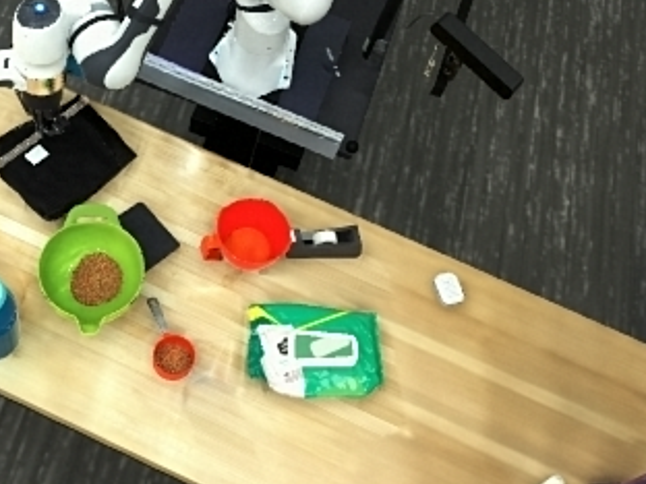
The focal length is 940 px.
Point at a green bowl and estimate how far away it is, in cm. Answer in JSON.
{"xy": [87, 253], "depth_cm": 173.9}
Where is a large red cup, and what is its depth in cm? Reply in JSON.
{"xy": [261, 232], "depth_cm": 182.8}
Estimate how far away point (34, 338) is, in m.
1.661
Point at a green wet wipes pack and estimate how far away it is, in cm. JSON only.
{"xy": [292, 367], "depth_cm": 166.4}
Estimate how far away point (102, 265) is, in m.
1.729
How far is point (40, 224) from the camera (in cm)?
177.2
